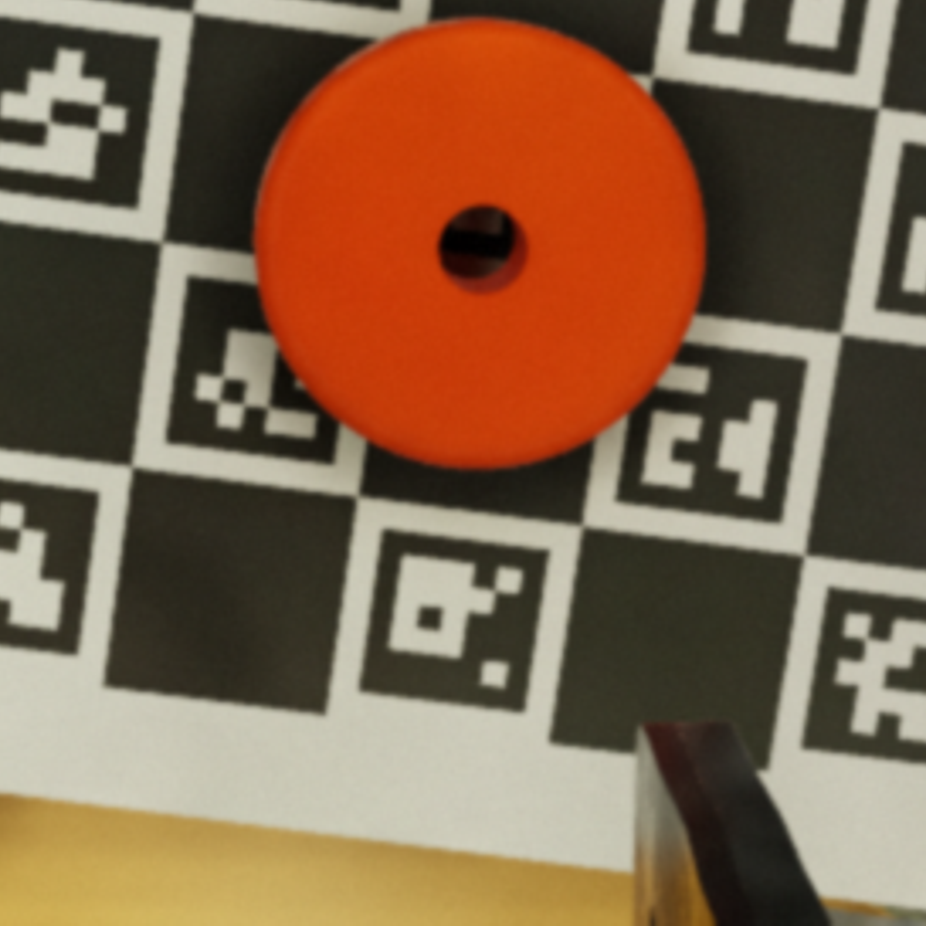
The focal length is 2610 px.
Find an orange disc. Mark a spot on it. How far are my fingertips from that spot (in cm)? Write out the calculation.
Where the fingertips would meet: pixel (241, 833), depth ≈ 18.5 cm
Orange disc: pixel (629, 252), depth ≈ 21.8 cm
Ahead = object depth - fingertip depth = 21.8 - 18.5 = 3.3 cm
Right of the fingertips ≈ 3.2 cm
Down from the fingertips ≈ -4.1 cm
Total distance = √(ahead² + right² + down²) = √(3.3² + 3.2² + (-4.1)²) = 6.2 cm
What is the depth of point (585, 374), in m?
0.219
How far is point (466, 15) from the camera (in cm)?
22.4
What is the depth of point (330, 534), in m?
0.229
